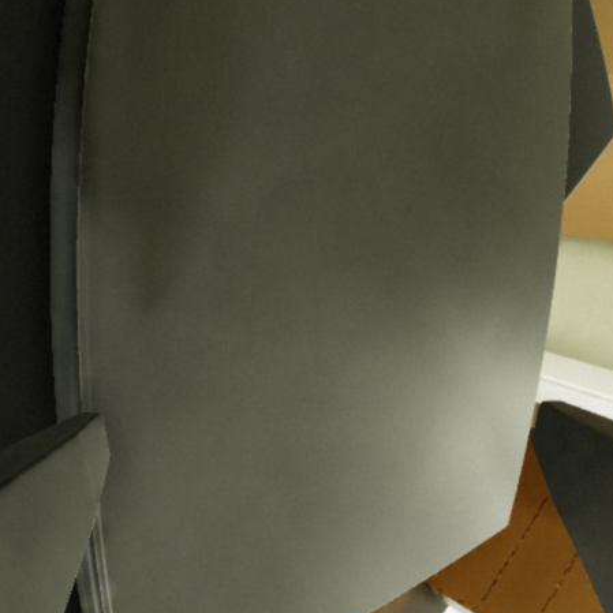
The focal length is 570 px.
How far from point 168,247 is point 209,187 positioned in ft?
0.057

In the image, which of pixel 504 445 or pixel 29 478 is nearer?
pixel 29 478

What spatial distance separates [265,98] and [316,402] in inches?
3.40

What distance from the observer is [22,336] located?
13.3 centimetres

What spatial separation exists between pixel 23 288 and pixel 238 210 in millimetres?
58

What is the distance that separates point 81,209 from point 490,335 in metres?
0.172

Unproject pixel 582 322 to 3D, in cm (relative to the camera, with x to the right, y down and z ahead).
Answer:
(61.7, 2.2, 117.0)

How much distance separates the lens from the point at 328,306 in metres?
0.162

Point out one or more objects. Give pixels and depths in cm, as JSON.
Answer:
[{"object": "laptop", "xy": [313, 357], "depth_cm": 16.1}]

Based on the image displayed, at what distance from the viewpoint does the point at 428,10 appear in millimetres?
170

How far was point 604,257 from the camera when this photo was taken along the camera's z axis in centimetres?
126.2

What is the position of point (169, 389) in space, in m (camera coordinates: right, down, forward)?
(-0.033, 0.019, 0.131)

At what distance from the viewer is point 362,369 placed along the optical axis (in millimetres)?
177

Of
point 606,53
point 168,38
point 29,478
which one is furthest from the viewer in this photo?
point 606,53

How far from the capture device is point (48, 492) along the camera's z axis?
7.7 cm

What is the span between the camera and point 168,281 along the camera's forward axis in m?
0.127

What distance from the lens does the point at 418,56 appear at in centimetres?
17.0

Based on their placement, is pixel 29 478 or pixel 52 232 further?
pixel 52 232
